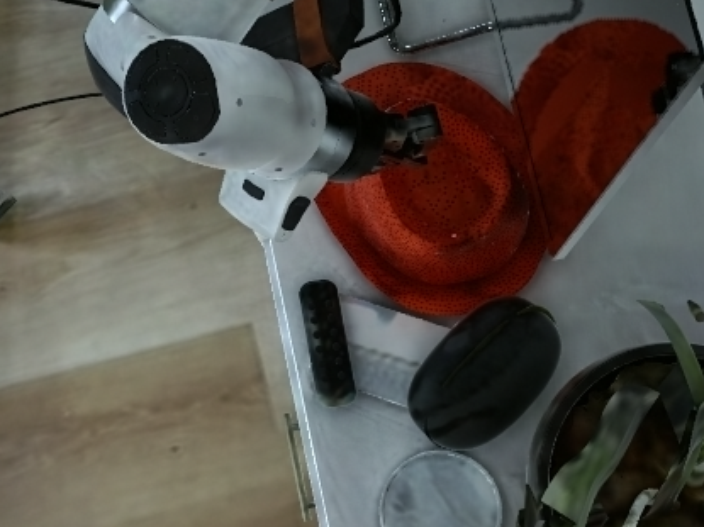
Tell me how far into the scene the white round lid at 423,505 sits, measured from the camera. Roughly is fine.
1.3 meters
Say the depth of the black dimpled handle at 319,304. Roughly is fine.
1.3 meters
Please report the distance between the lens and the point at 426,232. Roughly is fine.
1.2 meters
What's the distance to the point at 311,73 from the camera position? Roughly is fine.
1.0 meters
